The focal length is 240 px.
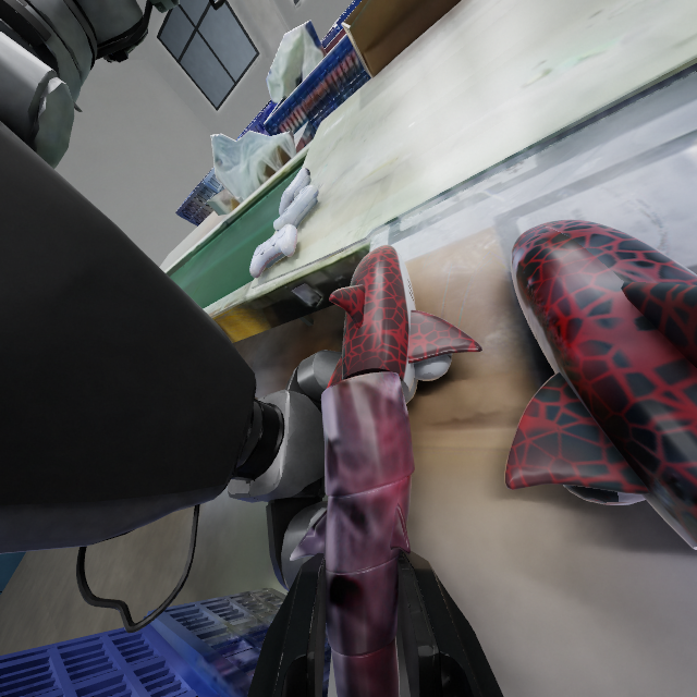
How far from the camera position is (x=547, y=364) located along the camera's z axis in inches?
5.62

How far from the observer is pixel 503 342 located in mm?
162

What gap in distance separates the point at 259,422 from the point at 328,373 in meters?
0.142

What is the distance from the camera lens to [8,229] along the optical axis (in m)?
0.111

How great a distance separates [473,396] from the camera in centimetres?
15.7

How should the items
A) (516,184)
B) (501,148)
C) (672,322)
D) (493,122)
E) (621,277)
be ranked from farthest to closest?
(493,122), (501,148), (516,184), (621,277), (672,322)

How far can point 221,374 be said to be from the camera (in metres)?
0.217

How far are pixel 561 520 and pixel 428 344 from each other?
102 millimetres

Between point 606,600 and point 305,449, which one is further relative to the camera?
point 305,449

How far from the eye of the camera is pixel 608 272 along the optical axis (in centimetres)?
9.8

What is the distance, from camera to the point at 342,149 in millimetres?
569

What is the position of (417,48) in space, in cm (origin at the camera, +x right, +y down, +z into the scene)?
(17.3, -75.2, 60.7)

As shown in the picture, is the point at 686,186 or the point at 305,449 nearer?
the point at 686,186

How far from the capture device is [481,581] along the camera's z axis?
0.116 meters

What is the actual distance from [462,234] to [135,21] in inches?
15.05

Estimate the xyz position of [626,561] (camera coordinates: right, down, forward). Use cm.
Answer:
(11.1, 8.5, 9.7)

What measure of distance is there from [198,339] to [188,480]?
10.7 centimetres
